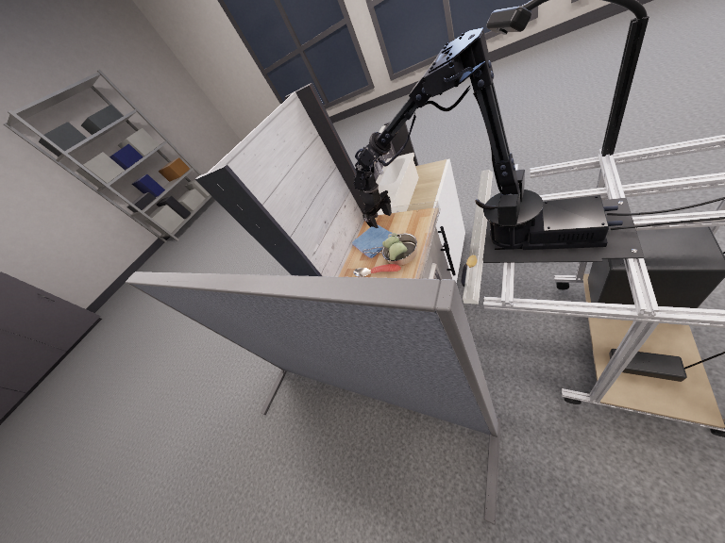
(1) Is pixel <546, 306> or the silver pot @ <406, 238> the nearer one?
Solution: pixel <546, 306>
(2) Is pixel <258, 531> or pixel <621, 100> the nearer one?
Solution: pixel <621, 100>
(3) Is pixel <512, 380> or pixel <269, 425> the nearer one?
Solution: pixel <512, 380>
(4) Is pixel <598, 375> or pixel <166, 431> the nearer one?
Solution: pixel <598, 375>
(5) how far between the silver pot @ <406, 238> and pixel <258, 531>
(in mm) Leave out the unit.
Solution: 1228
(6) Distance between pixel <598, 375> and pixel <512, 380> please
(in mm) Leave out the unit.
Solution: 244
